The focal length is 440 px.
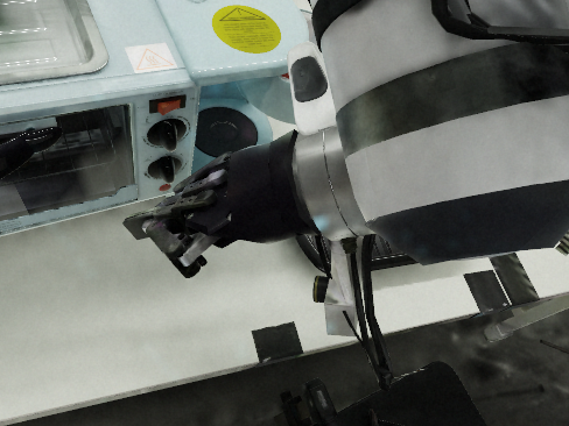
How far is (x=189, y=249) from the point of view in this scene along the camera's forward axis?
0.305 metres

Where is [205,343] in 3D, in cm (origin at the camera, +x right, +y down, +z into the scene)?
(-8.1, 13.5, 46.1)

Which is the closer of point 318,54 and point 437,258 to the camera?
point 437,258

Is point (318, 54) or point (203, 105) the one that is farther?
point (203, 105)

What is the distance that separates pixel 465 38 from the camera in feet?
0.453

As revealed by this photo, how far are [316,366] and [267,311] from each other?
0.828 meters

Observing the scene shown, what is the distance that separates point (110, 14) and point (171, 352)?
32.1cm

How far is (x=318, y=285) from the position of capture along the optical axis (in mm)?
326

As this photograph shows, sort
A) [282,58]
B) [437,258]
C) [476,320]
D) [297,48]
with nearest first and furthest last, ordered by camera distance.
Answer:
[437,258], [297,48], [282,58], [476,320]

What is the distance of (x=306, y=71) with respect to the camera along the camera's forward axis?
11.07 inches

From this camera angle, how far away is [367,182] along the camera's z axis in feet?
0.548

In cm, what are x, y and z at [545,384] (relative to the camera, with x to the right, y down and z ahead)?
(81.1, 53.5, 139.1)

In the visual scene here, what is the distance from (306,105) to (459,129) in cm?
15.0

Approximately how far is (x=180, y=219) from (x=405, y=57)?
241 millimetres

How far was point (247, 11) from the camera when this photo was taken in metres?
0.419

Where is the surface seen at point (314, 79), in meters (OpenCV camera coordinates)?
(0.019, -0.084, 0.278)

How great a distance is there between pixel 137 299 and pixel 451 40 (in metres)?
0.414

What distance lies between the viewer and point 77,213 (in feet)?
1.508

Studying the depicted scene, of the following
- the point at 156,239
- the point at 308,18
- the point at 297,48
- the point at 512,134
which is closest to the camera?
the point at 512,134

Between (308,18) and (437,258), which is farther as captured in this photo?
(308,18)

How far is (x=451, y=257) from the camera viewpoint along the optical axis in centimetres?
16.5

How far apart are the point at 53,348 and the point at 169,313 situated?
0.111 meters

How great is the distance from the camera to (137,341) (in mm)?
446
